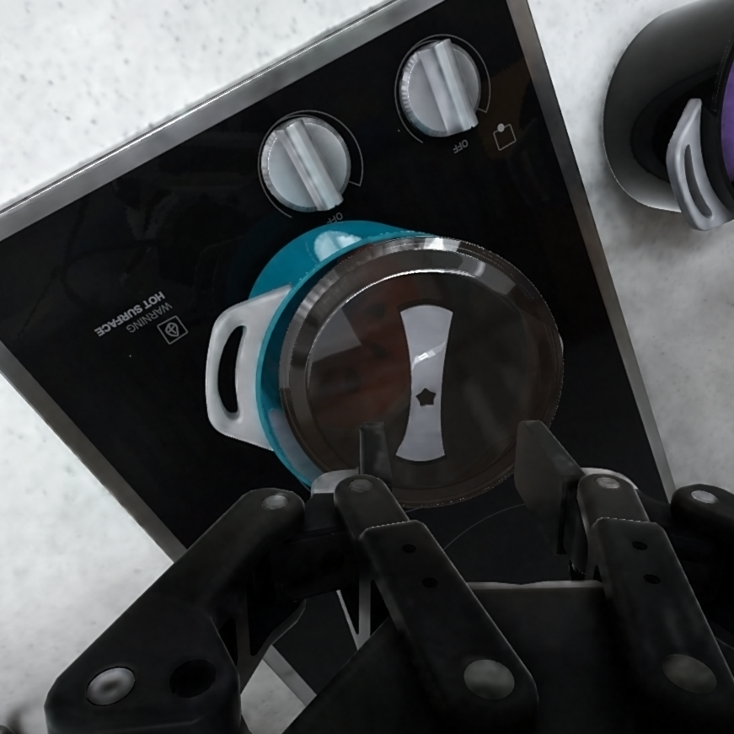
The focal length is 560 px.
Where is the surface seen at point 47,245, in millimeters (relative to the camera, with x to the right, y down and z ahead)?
(-137, -52, 242)

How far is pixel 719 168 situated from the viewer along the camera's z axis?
24.4 cm

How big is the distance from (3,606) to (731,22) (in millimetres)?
437

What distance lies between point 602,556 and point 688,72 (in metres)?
0.24

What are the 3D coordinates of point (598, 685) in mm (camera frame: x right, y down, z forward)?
(31, 43, 77)

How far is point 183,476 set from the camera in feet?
0.97

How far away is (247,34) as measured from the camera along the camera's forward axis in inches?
9.52

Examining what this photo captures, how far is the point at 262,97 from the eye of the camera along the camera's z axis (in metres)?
0.25

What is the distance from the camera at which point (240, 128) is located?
0.817 ft

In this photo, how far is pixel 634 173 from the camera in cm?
29.8

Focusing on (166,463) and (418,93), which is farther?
(166,463)

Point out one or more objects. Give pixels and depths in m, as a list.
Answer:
- stove knob [446, 83]: 0.249 m

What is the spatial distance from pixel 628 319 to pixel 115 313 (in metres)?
0.30

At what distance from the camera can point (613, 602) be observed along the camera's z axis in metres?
0.09

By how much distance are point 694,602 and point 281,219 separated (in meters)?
0.23

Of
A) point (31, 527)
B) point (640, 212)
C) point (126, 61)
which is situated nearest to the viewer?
point (126, 61)

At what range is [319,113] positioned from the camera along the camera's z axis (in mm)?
257

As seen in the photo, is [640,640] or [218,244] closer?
[640,640]
